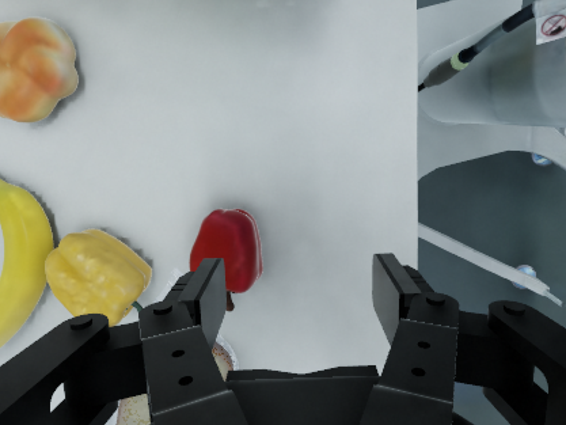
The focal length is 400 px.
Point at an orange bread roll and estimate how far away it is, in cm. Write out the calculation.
Position in the image: (12, 64)
Edge pixels: (17, 20), (28, 123)
Size in the image = sqrt((28 - 17)**2 + (123 - 20)**2) = 104 px
Actual size ~ 8.5 cm
Depth = focal length * actual size / size in the image = 400 * 8.5 / 104 = 32.7 cm
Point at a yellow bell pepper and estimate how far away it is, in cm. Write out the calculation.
Position in the image: (75, 281)
Edge pixels: (59, 243), (132, 309)
Size in the image = sqrt((132 - 59)**2 + (309 - 243)**2) = 98 px
Actual size ~ 9.2 cm
Depth = focal length * actual size / size in the image = 400 * 9.2 / 98 = 37.6 cm
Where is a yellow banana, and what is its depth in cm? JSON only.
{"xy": [19, 300], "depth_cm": 37.8}
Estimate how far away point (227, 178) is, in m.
0.396
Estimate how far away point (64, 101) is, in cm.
38.1
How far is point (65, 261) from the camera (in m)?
0.356
